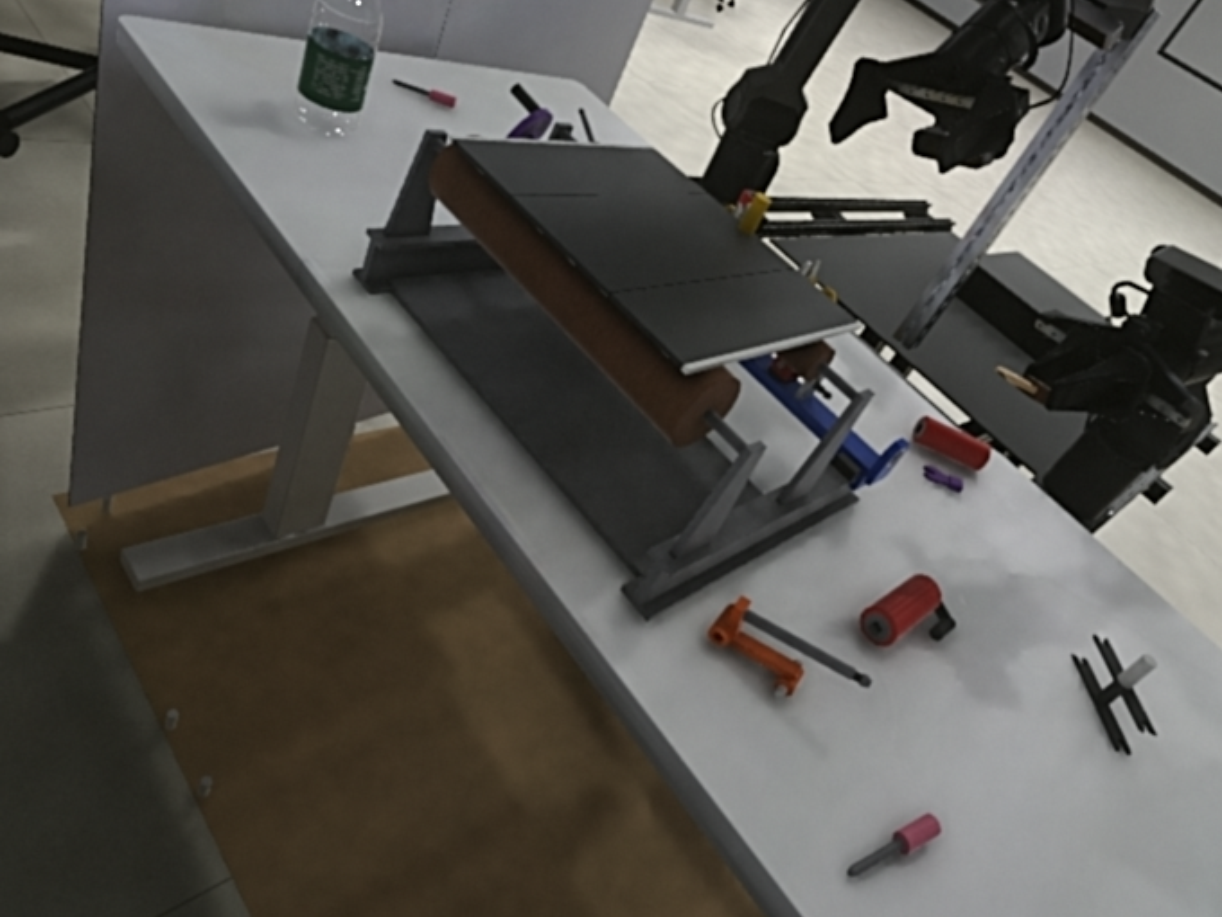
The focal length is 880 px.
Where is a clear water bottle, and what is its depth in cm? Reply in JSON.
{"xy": [320, 92], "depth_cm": 81.3}
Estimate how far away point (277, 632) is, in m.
1.257
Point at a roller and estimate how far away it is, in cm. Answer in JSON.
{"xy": [940, 443], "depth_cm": 88.1}
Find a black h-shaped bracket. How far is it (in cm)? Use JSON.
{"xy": [1129, 675], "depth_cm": 67.5}
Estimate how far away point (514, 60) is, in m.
1.285
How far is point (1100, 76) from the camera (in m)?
1.009
